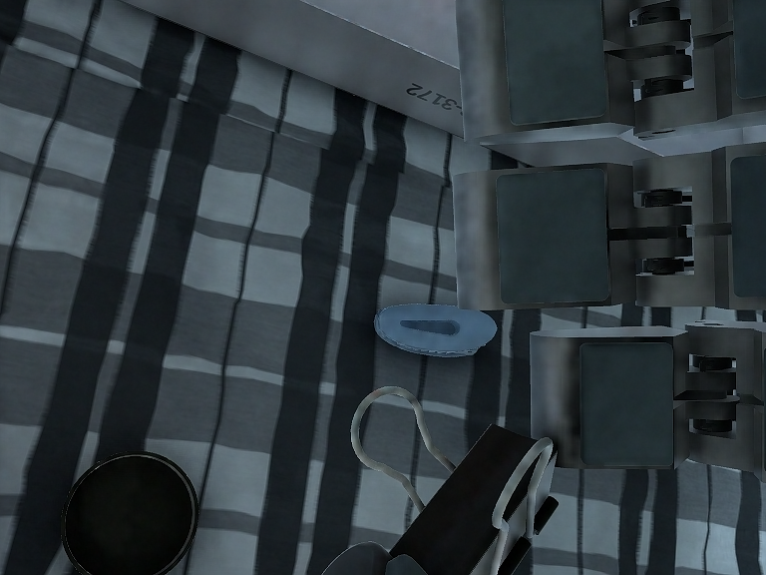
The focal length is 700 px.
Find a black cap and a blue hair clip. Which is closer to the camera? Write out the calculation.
Black cap: pixel (119, 518), depth: about 17.8 cm
Blue hair clip: pixel (429, 327), depth: about 22.0 cm
Comparison: 17.8 < 22.0
Closer to the camera: black cap
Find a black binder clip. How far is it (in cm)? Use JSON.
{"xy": [518, 488], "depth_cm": 11.9}
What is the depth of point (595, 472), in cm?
23.5
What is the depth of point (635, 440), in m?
0.125
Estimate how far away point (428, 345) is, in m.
0.217
